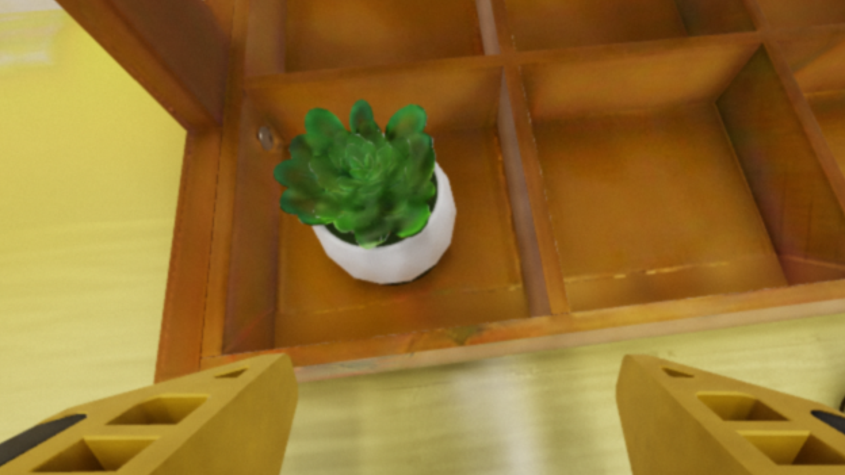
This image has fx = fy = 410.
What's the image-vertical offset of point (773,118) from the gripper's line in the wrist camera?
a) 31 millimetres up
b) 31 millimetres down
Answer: a)
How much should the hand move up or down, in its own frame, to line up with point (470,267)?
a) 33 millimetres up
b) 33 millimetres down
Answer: b)
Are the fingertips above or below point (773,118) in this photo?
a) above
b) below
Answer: b)
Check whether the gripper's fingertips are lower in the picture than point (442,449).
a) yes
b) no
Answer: b)
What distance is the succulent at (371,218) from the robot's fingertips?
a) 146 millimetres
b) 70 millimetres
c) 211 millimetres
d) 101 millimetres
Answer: b)
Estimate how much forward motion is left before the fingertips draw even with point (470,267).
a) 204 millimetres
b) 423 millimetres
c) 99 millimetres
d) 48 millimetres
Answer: c)
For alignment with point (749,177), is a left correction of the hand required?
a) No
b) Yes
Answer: a)
